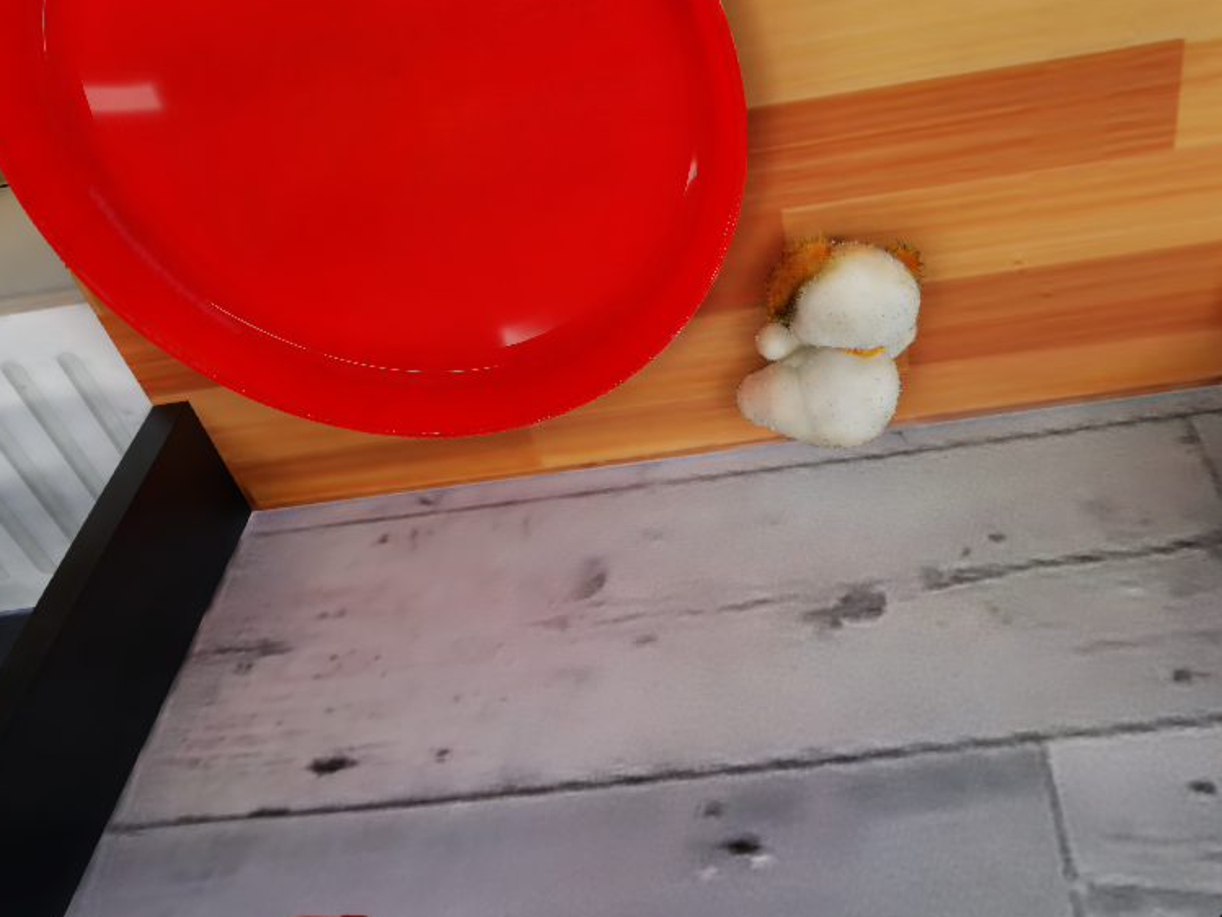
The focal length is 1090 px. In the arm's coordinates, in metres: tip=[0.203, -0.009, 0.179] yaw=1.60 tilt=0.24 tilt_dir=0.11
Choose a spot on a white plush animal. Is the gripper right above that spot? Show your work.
White plush animal: pixel (832, 302)
Spot straight below the gripper: (741, 36)
Error right in the picture ≈ 0.023 m
Error up in the picture ≈ -0.057 m
Picture right, in the arm's axes = (cos(yaw), sin(yaw)) = (cos(1.60), sin(1.60)) = (-0.029, 1.000)
Picture up, in the arm's axes = (-sin(yaw), cos(yaw)) = (-1.000, -0.029)
Move = error right * picture right + error up * picture up = 0.023 * (-0.029, 1.000) + (-0.057) * (-1.000, -0.029) = (0.056, 0.025) m
New position = tip + move = (0.203, -0.009) + (0.056, 0.025) = (0.259, 0.016) m
Distance to move = sqrt(0.056^2 + 0.025^2) = 0.061 m
Lined up (within 0.02 m)? 0.061 >= 0.02, so no
